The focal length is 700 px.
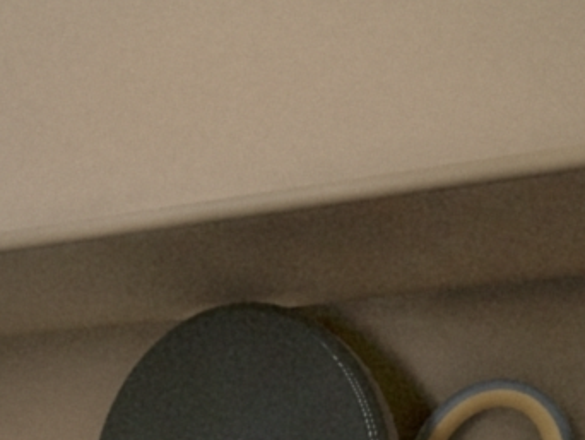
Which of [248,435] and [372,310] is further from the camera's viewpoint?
[372,310]

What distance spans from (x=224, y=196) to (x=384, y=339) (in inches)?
4.95

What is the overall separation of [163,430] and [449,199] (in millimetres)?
118

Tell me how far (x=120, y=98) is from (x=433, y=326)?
0.133 metres

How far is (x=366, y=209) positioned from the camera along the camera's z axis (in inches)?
4.45

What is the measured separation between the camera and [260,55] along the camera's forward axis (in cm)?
12.1

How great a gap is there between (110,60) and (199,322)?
0.092m

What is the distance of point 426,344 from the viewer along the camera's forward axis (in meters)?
0.220

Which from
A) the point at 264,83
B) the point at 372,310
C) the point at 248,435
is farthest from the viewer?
the point at 372,310

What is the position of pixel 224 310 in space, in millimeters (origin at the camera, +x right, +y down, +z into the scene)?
(-19, 25, 197)

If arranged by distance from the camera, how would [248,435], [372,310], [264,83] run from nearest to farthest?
[264,83] < [248,435] < [372,310]

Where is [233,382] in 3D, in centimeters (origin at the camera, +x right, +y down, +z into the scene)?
(-1.6, 4.3, 18.9)

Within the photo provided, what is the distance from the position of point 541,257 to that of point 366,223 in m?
0.072

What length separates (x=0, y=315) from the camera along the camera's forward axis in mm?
197

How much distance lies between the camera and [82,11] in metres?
0.138

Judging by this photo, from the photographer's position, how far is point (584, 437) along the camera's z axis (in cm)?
20.3

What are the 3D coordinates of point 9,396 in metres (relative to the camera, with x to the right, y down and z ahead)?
(-0.100, 0.062, 0.255)

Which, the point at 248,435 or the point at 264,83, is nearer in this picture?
the point at 264,83

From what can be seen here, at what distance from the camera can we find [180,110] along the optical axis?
0.121 m

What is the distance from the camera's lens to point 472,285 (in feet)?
0.703

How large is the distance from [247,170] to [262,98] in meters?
0.014

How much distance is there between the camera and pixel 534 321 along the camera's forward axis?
0.698 feet
